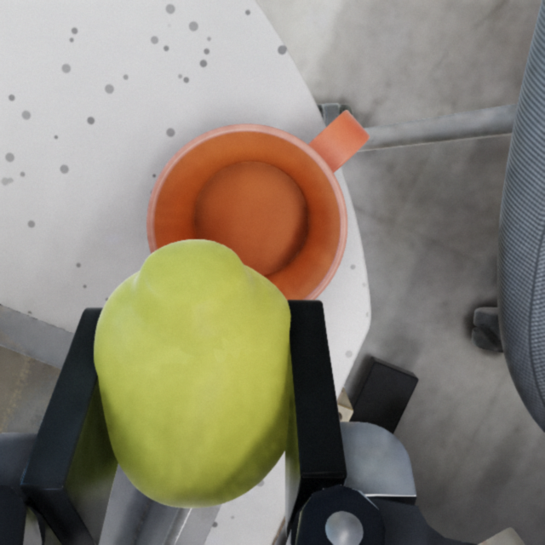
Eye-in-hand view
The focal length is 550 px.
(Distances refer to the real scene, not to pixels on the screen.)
Could you work out the distance between point (143, 314) and point (448, 40)? No need to be exact.
Answer:
They're about 0.76 metres apart.
Which has more distance from the camera: point (448, 446) or point (532, 60)?
Answer:
Point (448, 446) sits farther back.
Q: distance between point (371, 193) and point (325, 224)? No need to be exact.
Answer:
That's roughly 0.60 metres.
Give me the range from the camera to point (448, 40). No need to be exact.
Answer:
Point (448, 40) sits about 0.73 metres away.
How far apart, point to point, are point (539, 2) and point (448, 446)? No need to be exact.
Answer:
Straight line: 0.62 metres.
which is nearer, point (539, 2) or point (325, 224)
Answer:
Point (325, 224) is closer to the camera.
